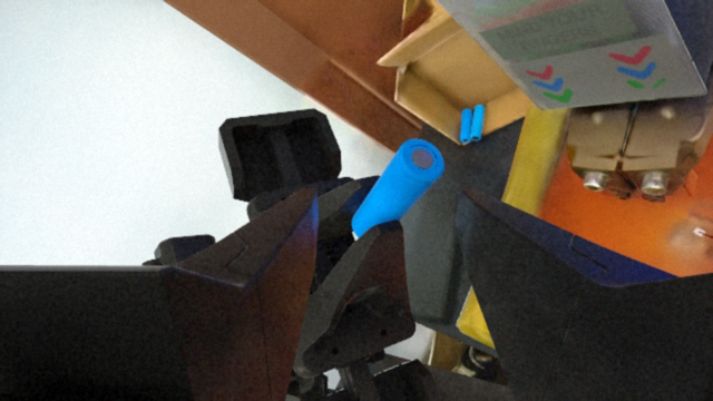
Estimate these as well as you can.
What translation of the gripper, in its own frame, lands the fingertips on the spot at x=453, y=3 in centimetres? Reply in plain English.

Estimate: 3.2 centimeters to the right, 4.7 centimeters up and 8.4 centimeters forward.

How far is it from the fingertips to the spot at x=368, y=232 in centimetres? Reply in plain English.

2.6 centimeters, roughly.

left or right of the jaws: the spot at x=592, y=130
Reply in plain English.

Hmm, right.

How far must the end effector move forward until its tips are level with the spot at x=592, y=130 in centimetres? Reply in plain English.

About 10.2 centimeters, forward only.

